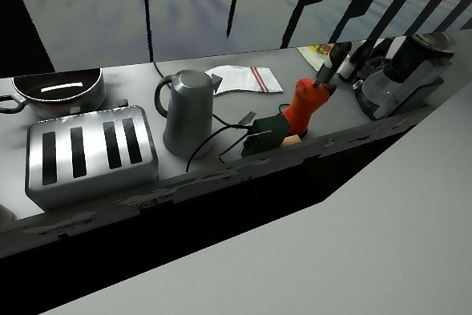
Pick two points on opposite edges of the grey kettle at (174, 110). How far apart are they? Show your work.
Actual span ≈ 17.9 cm
Edges: (155, 107), (212, 118)
Span in pixels = sqrt((212 - 155)^2 + (118 - 107)^2) = 58 px
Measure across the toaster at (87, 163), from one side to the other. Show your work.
Actual span ≈ 24.0 cm
Edges: (72, 107), (97, 197)
Span in pixels = sqrt((97 - 72)^2 + (197 - 107)^2) = 93 px
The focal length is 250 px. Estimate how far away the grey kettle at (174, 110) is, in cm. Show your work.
Distance from the camera = focal length * actual span / span in pixels = 250 * 17.9 / 58 = 77.2 cm
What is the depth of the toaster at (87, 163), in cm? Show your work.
Distance from the camera = focal length * actual span / span in pixels = 250 * 24.0 / 93 = 64.5 cm
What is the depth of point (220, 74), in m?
1.09
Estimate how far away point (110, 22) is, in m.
0.37
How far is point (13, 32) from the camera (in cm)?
24.8
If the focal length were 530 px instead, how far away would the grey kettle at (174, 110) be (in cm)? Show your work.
Distance from the camera = focal length * actual span / span in pixels = 530 * 17.9 / 58 = 163.6 cm
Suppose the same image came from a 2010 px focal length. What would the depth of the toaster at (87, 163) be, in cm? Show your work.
Distance from the camera = focal length * actual span / span in pixels = 2010 * 24.0 / 93 = 518.7 cm
